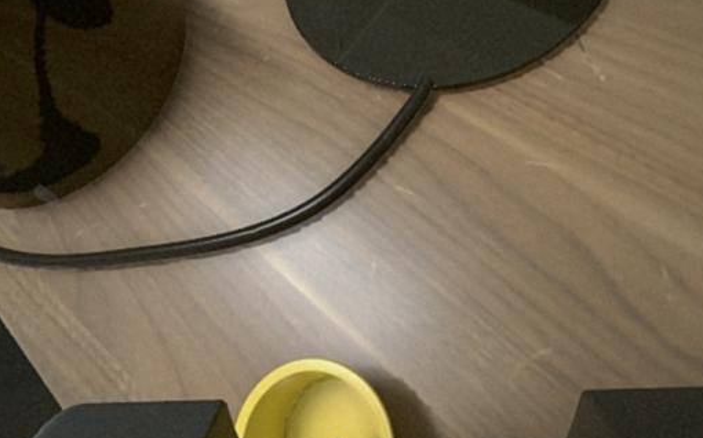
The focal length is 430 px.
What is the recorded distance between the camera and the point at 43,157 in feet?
0.70

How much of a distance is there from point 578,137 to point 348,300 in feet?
0.40

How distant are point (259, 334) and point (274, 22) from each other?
0.541ft

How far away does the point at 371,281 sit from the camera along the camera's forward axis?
0.19m

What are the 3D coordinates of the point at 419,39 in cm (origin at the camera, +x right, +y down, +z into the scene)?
(3.4, -8.8, 20.3)

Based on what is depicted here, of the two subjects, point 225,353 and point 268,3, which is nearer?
point 225,353

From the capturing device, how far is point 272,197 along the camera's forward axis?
0.686ft

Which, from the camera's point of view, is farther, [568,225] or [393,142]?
[393,142]

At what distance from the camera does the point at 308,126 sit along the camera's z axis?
0.702 feet

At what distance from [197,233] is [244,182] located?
0.03m

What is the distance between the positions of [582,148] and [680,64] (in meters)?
0.06

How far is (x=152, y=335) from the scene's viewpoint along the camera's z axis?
0.679ft

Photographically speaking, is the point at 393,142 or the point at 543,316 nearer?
the point at 543,316

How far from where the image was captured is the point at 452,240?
0.598 ft

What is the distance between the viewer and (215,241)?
0.660 feet

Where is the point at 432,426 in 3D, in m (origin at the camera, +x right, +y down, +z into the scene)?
(0.031, 0.077, 0.168)

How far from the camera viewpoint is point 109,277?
221mm

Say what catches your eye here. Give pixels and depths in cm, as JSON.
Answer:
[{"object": "kettle power cable", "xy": [26, 259], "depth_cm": 22.6}]
